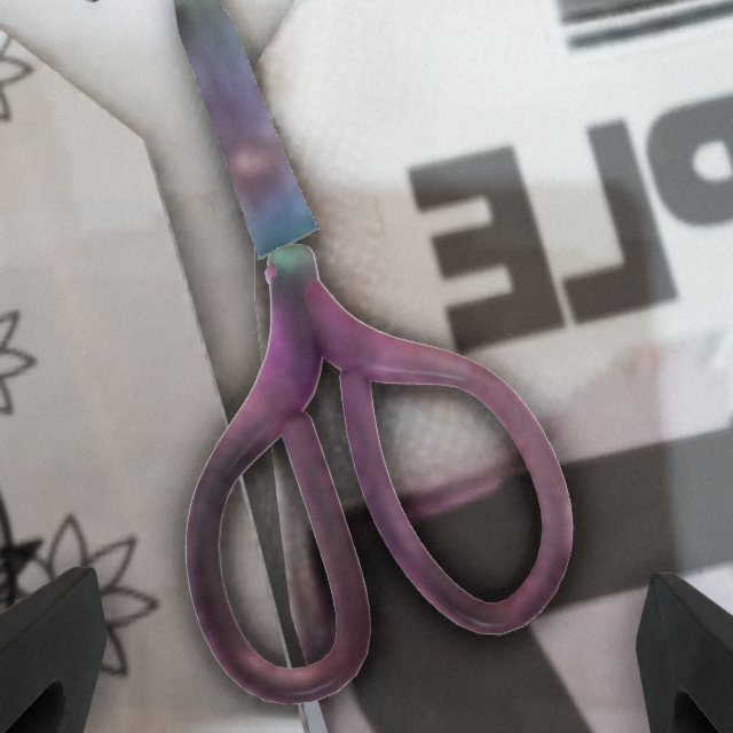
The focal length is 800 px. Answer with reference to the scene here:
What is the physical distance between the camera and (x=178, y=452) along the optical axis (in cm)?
13.3

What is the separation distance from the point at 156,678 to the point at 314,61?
10.8cm

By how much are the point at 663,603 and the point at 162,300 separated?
0.298 feet

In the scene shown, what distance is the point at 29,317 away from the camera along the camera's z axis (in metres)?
0.14

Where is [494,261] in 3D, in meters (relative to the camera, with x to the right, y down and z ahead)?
(0.022, -0.018, 0.137)

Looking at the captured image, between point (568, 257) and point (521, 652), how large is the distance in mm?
66

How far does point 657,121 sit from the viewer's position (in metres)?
0.14

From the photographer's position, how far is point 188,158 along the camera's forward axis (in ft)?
0.47

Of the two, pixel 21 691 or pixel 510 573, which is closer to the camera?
pixel 21 691

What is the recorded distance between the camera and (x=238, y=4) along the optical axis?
0.15 metres

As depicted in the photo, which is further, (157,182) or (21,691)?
(157,182)

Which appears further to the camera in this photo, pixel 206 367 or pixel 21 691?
pixel 206 367

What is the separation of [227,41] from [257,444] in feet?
0.22

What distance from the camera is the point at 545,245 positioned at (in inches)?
5.43

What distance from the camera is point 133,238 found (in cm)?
13.8

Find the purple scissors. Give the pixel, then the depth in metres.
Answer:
(375,354), 0.124 metres

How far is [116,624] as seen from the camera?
0.13 m

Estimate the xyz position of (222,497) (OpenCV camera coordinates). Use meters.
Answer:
(-0.022, 0.020, 0.124)
